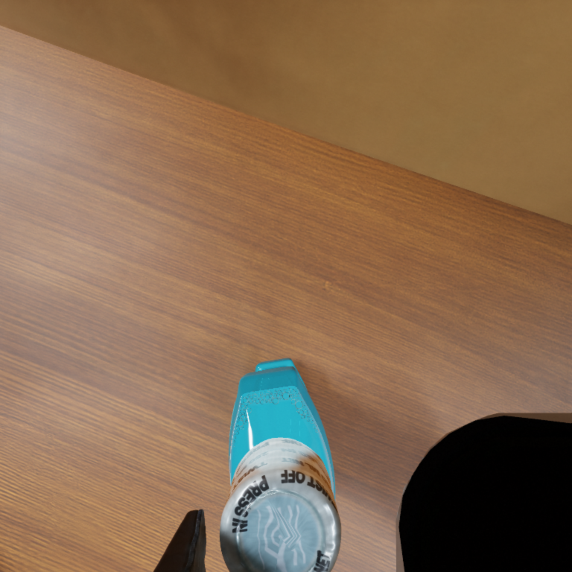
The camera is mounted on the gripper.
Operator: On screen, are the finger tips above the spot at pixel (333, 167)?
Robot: No.
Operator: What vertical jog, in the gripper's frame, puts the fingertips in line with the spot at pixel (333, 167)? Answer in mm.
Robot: 75 up
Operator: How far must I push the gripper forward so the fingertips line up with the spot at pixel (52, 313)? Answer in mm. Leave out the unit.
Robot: 178
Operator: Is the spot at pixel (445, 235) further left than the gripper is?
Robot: No.
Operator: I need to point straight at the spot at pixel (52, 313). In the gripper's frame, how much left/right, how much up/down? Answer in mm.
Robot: 181 to the left and 21 down
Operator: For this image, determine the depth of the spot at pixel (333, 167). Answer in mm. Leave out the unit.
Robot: 295
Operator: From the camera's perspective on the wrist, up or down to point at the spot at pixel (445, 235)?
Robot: up
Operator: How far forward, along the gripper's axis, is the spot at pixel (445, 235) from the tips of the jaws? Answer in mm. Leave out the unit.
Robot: 208
